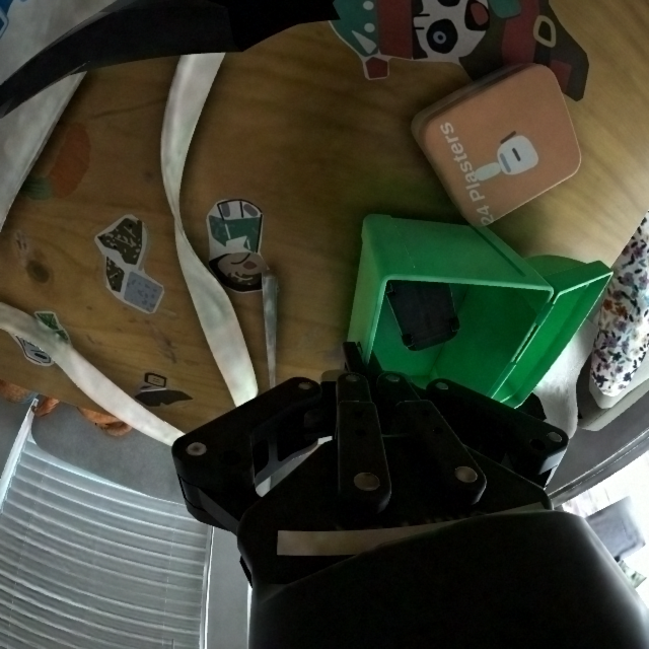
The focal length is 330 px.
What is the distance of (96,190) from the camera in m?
0.14

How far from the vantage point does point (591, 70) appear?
0.10 metres

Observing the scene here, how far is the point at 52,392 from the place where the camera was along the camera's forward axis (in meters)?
0.27

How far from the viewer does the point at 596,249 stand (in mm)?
174

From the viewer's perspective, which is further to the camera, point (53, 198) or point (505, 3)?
point (53, 198)

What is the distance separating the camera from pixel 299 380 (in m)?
0.12

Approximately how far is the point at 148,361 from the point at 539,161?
0.931ft

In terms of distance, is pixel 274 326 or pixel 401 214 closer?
pixel 401 214

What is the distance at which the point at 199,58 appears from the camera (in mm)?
95

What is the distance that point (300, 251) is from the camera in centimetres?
17.8

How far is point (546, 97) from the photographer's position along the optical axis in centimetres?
9.7

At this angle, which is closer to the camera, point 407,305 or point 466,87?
point 466,87

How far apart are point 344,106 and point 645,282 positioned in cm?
107.2

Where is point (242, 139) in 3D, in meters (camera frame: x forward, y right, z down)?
(0.134, -0.037, -0.085)

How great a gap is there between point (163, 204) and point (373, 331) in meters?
0.12

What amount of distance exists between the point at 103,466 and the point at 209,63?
117.7 centimetres

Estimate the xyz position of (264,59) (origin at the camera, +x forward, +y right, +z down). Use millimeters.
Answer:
(109, -25, -112)
